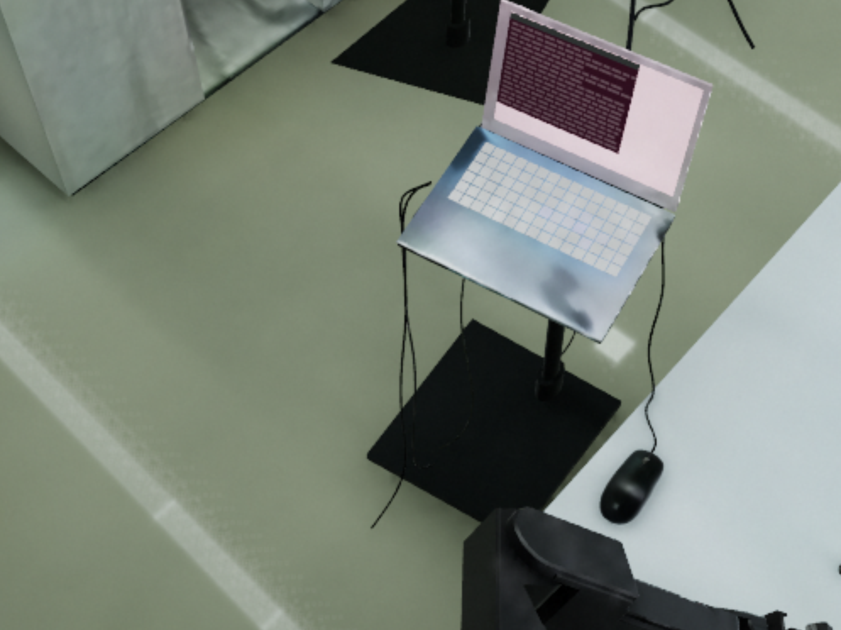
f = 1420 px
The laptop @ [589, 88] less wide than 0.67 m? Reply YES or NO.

YES

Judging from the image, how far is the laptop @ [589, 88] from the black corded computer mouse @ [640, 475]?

about 0.53 m

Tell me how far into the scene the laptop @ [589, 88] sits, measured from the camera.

about 1.96 m

